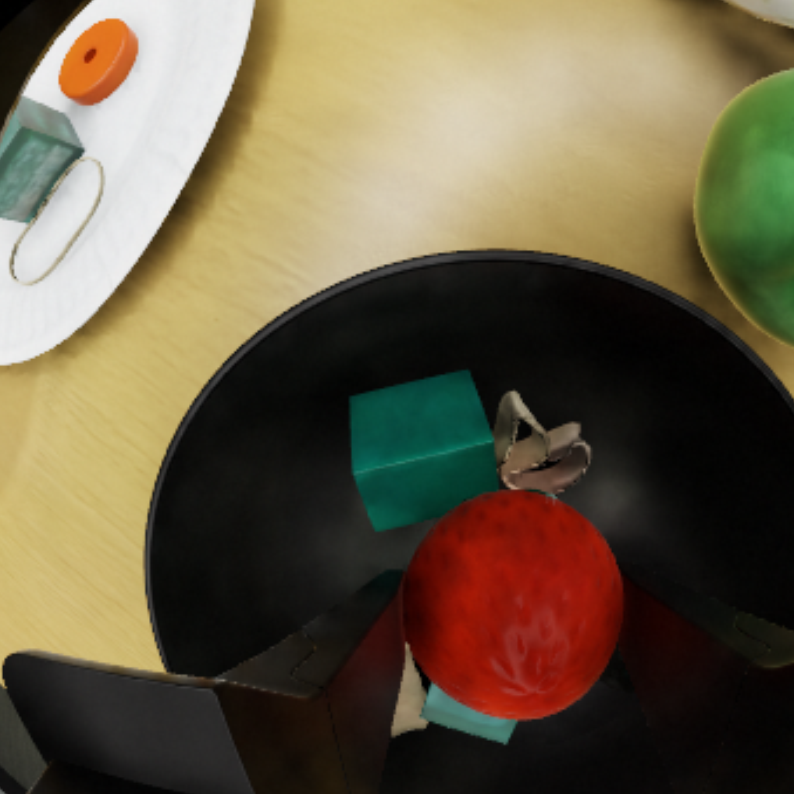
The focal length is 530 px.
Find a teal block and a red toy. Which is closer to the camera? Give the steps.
Teal block: pixel (397, 432), depth ≈ 12.7 cm
Red toy: pixel (542, 567), depth ≈ 8.8 cm
Comparison: 8.8 < 12.7
Closer: red toy
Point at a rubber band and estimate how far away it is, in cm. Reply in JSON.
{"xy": [563, 474], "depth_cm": 15.5}
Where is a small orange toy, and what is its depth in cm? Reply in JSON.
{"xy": [87, 80], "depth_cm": 12.4}
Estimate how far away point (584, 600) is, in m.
0.088
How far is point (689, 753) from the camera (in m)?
0.072
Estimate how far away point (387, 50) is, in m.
0.137
